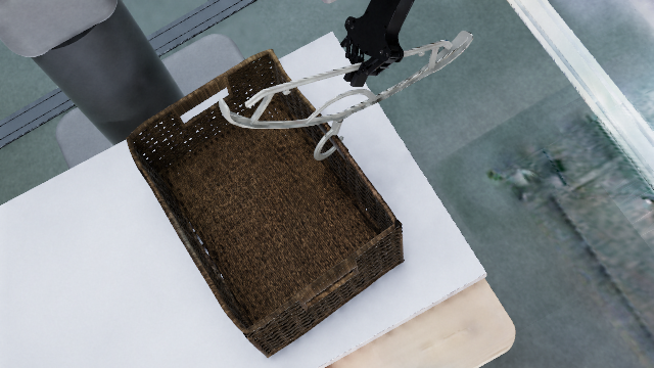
* **Distance (the light grey plastic clothes hanger seen at 445,57, the surface at 340,152):** 20.4 cm
* **the surface at 111,137 depth estimate:** 140.2 cm
* **the light grey plastic clothes hanger seen at 445,57 camera range:** 110.0 cm
